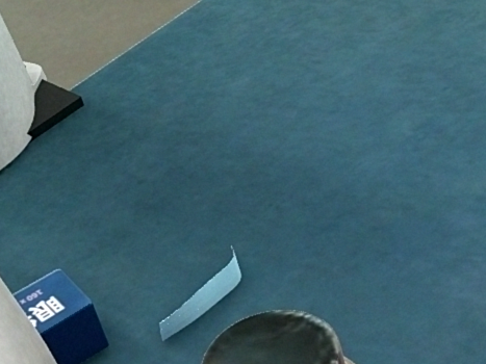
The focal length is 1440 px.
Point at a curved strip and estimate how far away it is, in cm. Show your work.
Pixel: (207, 300)
Edges: (164, 339), (237, 262)
Size in pixels = sqrt((237 - 164)**2 + (339 - 262)**2) = 106 px
Actual size ~ 6.3 cm
Distance from the camera = focal length * actual size / size in pixels = 1440 * 6.3 / 106 = 85.6 cm
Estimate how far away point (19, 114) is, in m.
0.996
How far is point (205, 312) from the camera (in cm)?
83.3
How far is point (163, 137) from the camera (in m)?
0.974
